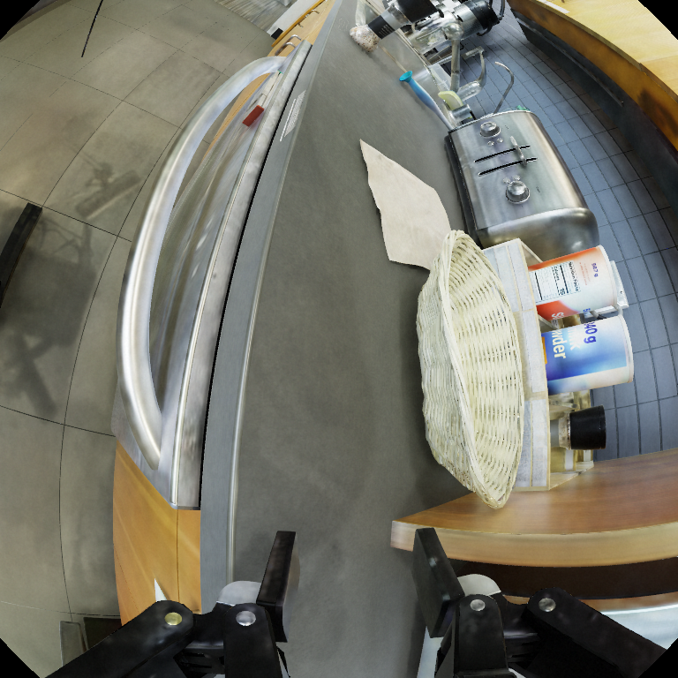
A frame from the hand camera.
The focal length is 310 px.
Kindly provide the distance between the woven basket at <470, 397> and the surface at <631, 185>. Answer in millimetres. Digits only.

718

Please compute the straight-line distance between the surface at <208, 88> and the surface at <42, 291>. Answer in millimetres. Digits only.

1256

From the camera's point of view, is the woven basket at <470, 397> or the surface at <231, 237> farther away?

woven basket at <470, 397>

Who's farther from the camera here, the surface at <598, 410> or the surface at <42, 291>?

surface at <42, 291>

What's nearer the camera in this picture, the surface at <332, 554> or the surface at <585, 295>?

surface at <332, 554>

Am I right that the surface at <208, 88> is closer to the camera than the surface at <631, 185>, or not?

No.

